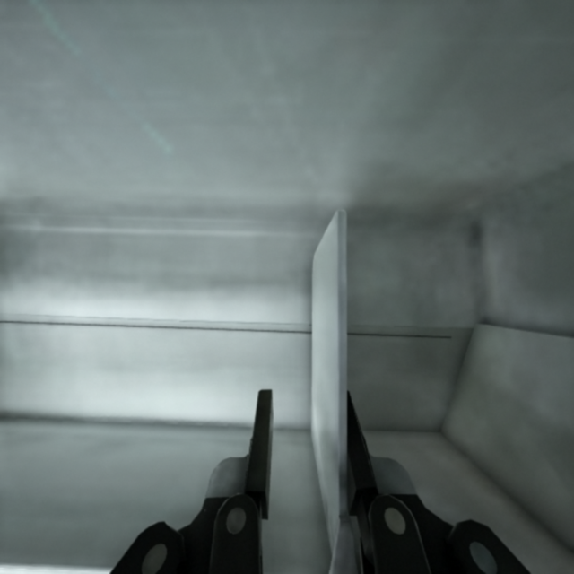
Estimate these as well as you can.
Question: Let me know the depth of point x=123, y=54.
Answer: Approximately 0.061 m.

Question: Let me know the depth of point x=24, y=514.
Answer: Approximately 0.095 m.

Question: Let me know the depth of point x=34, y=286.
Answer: Approximately 0.169 m.

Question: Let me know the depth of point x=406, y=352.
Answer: Approximately 0.166 m.

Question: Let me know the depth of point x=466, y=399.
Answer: Approximately 0.152 m.

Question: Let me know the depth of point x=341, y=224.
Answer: Approximately 0.075 m.

